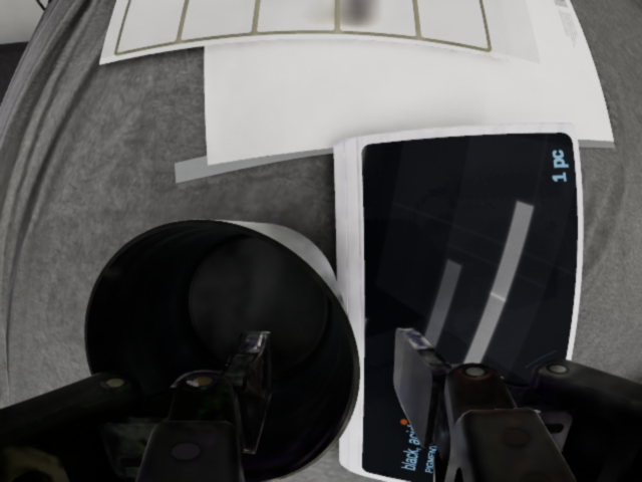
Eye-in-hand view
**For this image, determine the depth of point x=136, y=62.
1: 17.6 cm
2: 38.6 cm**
1

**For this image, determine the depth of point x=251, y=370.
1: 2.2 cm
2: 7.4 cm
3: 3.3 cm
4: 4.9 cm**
2

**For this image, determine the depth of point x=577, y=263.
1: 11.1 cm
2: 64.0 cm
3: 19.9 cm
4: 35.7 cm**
1

